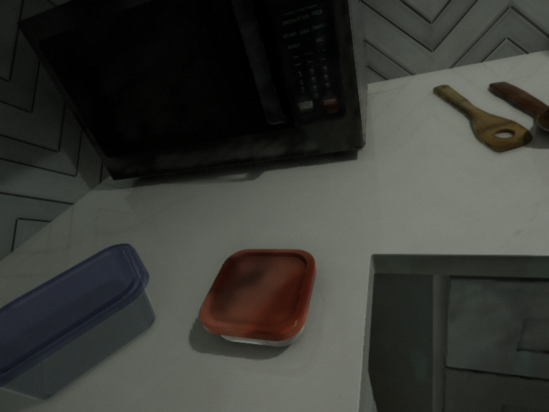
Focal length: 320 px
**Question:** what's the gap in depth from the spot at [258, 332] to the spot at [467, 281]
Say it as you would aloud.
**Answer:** Three inches

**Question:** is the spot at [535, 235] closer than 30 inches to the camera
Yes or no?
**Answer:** Yes

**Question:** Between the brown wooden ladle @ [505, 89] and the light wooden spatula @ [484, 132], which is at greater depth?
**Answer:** The brown wooden ladle

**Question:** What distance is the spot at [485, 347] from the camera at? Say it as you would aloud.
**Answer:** Sixteen inches

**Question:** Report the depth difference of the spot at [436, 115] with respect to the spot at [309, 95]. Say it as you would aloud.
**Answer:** Four inches

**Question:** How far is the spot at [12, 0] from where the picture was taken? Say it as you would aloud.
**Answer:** Twenty-four inches

